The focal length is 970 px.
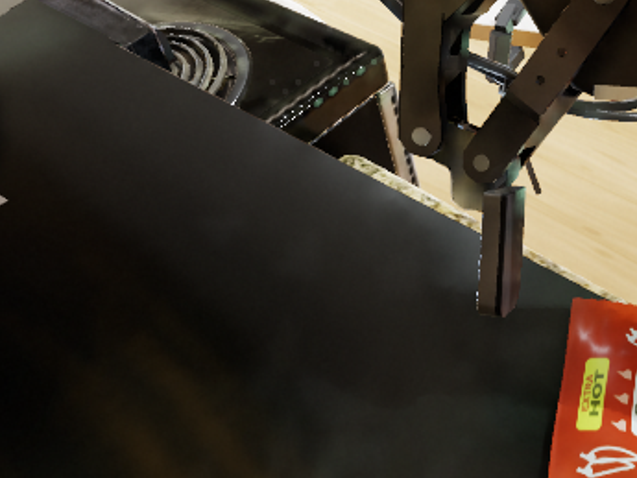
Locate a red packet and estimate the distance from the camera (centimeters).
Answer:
(624,434), 26.5 centimeters

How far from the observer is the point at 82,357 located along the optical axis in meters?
0.353

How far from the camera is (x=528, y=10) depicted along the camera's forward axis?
25.5 cm

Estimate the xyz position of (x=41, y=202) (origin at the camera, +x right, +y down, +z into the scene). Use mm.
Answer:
(-117, -16, 424)

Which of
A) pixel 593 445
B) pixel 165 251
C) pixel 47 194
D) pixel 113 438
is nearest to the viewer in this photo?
pixel 593 445

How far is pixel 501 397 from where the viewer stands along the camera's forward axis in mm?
295

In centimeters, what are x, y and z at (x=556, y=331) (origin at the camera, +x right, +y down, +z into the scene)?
(7.7, 3.0, 30.7)

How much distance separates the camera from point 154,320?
0.357 m

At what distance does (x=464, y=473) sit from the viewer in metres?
0.280

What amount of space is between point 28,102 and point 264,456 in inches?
10.17

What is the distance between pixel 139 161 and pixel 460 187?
19.4 centimetres

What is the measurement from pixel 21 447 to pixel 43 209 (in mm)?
122

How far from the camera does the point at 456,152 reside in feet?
0.898

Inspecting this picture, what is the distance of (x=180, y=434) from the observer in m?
0.317

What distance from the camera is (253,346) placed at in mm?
335

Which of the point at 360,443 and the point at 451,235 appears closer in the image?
the point at 360,443

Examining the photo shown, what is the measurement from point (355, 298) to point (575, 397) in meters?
0.089

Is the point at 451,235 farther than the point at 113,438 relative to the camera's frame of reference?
Yes
